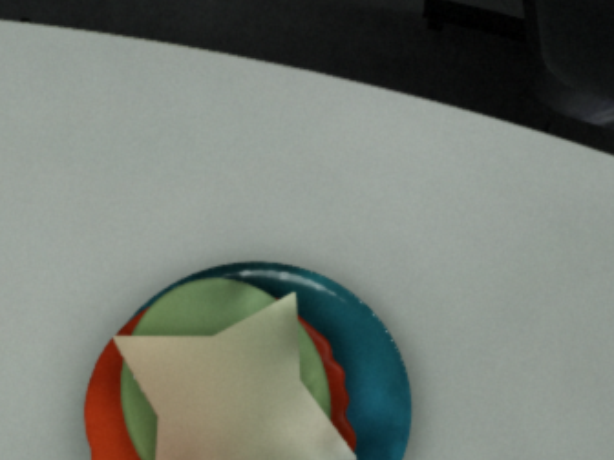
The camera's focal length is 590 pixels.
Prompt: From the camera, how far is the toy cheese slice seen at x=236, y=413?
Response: 15.4 cm

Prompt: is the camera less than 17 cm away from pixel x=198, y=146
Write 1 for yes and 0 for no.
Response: 0

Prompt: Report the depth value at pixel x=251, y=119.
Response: 25.1 cm

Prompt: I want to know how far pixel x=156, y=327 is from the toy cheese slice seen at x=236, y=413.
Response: 3.8 cm

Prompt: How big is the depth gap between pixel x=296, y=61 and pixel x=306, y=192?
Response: 114.7 cm

